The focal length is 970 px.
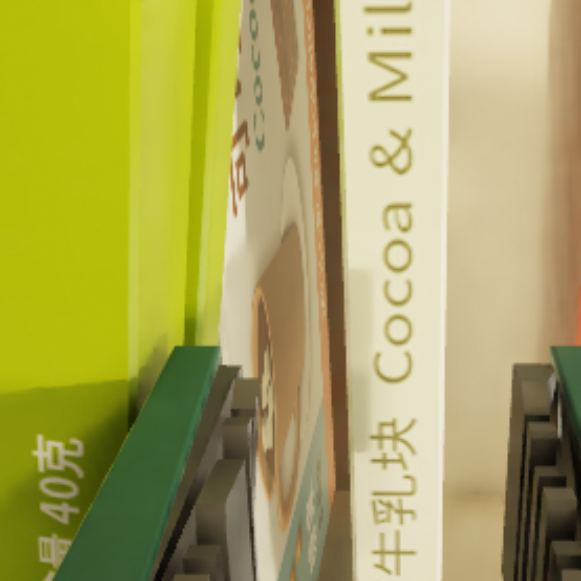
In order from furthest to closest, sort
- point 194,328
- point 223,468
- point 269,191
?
1. point 269,191
2. point 194,328
3. point 223,468

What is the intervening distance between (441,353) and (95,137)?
0.175 ft

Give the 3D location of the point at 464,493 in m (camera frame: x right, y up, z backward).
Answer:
(0.040, -0.046, -0.220)

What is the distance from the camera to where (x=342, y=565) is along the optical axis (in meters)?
0.202

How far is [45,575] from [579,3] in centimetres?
13.1

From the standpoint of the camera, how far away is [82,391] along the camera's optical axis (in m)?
0.083

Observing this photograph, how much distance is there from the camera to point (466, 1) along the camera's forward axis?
17.1 cm

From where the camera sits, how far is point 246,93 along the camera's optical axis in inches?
4.83

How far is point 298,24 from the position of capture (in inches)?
6.31

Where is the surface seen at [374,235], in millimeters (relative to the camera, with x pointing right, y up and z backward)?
(9, 6, -105)

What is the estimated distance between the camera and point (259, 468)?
0.446ft

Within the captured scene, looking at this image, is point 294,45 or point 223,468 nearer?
point 223,468

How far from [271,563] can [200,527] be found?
0.085m

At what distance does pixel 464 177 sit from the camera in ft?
0.610

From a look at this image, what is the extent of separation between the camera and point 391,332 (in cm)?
11.1

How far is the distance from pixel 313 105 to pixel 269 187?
0.146 feet

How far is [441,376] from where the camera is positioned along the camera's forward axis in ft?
0.370

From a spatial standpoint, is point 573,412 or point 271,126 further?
point 271,126

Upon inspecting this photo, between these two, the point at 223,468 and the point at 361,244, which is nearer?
the point at 223,468

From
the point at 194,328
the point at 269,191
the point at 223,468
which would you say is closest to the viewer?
the point at 223,468

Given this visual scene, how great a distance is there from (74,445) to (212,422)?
0.054 feet

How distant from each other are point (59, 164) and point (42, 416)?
0.023 metres

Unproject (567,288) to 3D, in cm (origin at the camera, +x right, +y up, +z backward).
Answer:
(5.6, 0.0, -19.3)
